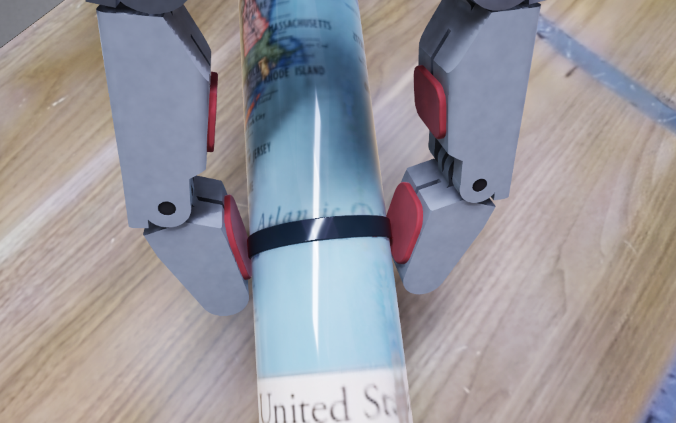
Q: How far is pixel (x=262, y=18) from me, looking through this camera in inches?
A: About 9.0in.
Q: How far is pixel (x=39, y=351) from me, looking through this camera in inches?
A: About 11.0in.
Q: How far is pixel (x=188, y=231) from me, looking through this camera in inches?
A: About 7.2in.
